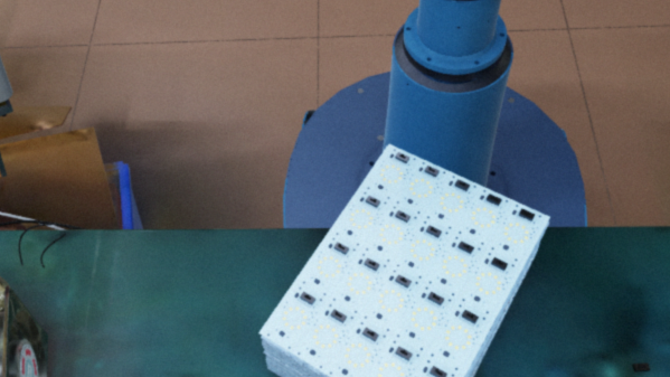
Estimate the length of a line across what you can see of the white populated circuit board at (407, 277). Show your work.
Physical size ≈ 16.7 cm
Edges: (329, 229), (490, 328)
Apparent size = √((490 - 329)² + (328 - 229)²) = 189 px
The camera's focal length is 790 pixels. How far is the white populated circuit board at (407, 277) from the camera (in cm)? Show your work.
Distance = focal length × physical size / apparent size = 790 × 16.7 / 189 = 69.8 cm
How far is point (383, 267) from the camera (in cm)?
72.5
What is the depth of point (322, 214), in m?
1.40
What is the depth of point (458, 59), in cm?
103.8
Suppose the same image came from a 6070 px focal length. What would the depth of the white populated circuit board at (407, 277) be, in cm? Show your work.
Distance = focal length × physical size / apparent size = 6070 × 16.7 / 189 = 536.3 cm
